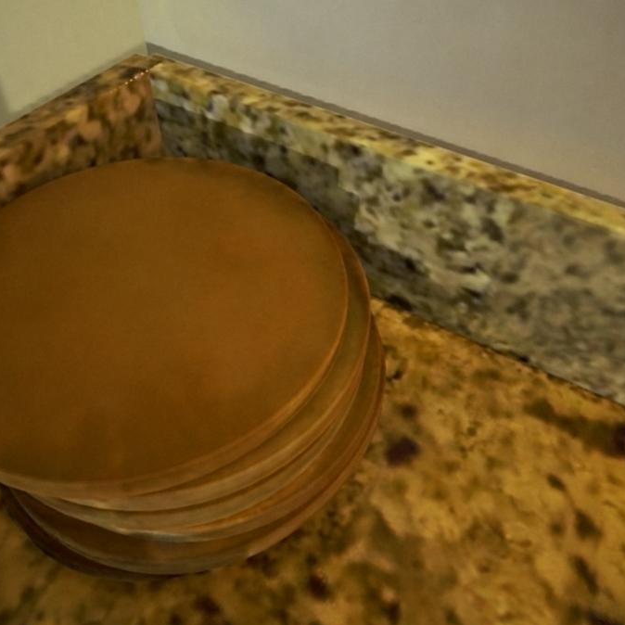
### By what amount is the point at (334, 127) deeper than the round brown disc @ (137, 389) (cm)? Digits only.
8.1

### Judging from the image, how far is the point at (327, 466) from the round brown disc @ (137, 389) (cm)? Digits only.
7.7

### Based on this photo, what's the distance between the point at (428, 507) and the point at (414, 584) (cm)? Digits only.
3.4

### How far does the point at (301, 113) lie from the point of view of this shot (cm)? Digits only.
30.5

### Taking 20 cm as the threshold, is the point at (428, 507) beyond it from the camera?
yes

